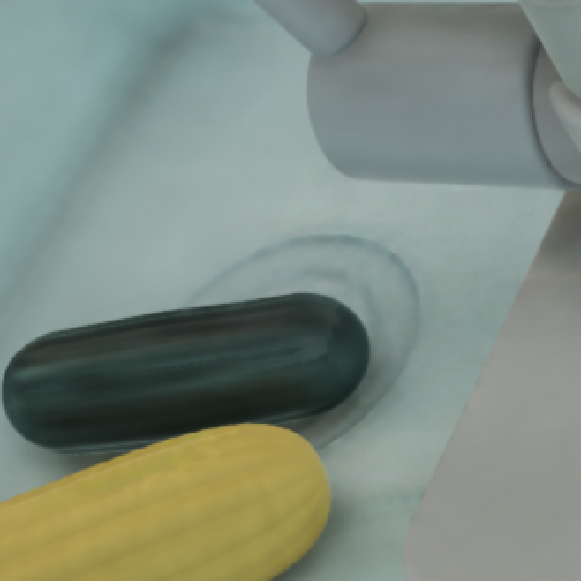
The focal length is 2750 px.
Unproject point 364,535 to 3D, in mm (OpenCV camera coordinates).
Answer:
(13, 42, 468)

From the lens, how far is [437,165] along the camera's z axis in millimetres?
368

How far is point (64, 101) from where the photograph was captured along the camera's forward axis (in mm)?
574

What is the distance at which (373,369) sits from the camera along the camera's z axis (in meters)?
0.498

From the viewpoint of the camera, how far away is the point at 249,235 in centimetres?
54.0

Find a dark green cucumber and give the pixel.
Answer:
(53, 408)

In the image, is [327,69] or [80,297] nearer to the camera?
[327,69]

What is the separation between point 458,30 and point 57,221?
0.220 metres

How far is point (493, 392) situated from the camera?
0.374 metres

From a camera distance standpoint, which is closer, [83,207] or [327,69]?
[327,69]

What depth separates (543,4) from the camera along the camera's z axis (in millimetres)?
334

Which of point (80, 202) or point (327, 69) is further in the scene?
point (80, 202)

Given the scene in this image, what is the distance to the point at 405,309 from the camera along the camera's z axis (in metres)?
0.505

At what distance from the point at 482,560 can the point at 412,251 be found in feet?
0.539

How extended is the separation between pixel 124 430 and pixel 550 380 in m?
0.142

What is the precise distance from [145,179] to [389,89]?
0.206 m

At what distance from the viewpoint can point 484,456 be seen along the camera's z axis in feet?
1.205

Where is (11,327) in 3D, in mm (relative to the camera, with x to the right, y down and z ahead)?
(-56, 7, 555)
